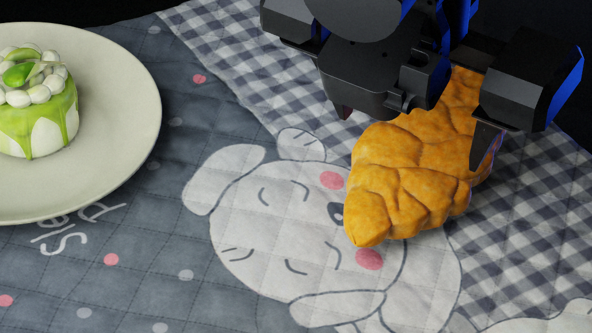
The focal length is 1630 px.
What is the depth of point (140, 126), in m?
1.083
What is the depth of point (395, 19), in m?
0.821
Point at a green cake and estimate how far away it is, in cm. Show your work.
Pixel: (18, 113)
Edges: (20, 47), (34, 157)
Size in the image = √((34 − 20)² + (157 − 47)²) = 111 px
Real size ≈ 7.3 cm
Distance from the camera = focal length × real size / size in the image = 1630 × 7.3 / 111 = 107.2 cm
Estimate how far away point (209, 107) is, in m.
1.119
